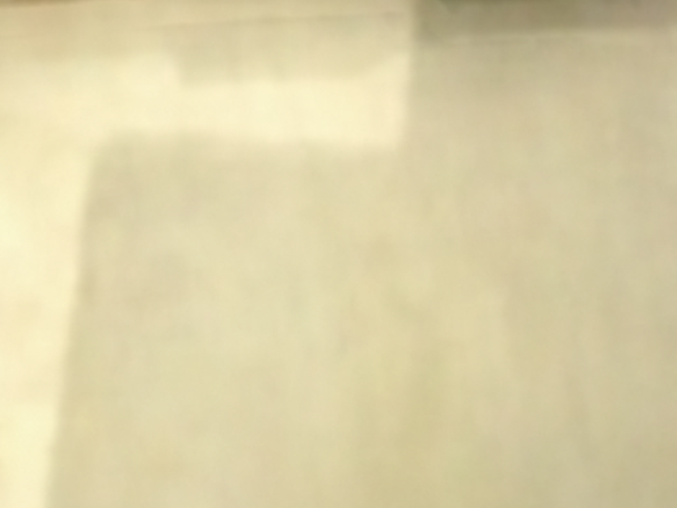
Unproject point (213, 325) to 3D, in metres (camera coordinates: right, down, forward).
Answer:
(-0.019, 0.011, 0.192)

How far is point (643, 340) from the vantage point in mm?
195

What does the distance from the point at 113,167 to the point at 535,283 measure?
0.226 ft

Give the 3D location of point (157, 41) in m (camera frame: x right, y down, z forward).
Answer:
(-0.029, -0.034, 0.204)

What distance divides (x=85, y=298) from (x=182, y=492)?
0.03 metres

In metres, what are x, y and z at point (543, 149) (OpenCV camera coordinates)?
(0.033, -0.017, 0.202)

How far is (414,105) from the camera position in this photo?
203 mm

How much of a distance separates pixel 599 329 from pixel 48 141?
0.09 metres

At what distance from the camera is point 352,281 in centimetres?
19.5

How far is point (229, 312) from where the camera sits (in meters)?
0.19

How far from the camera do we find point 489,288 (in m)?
0.20

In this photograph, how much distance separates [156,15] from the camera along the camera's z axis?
205 millimetres

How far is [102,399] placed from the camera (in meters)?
0.19

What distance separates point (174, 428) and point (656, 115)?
9.2cm

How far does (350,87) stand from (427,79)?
0.01 meters

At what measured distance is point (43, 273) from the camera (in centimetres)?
19.3

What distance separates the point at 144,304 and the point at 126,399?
15 millimetres

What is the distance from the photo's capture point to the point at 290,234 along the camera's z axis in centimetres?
19.6
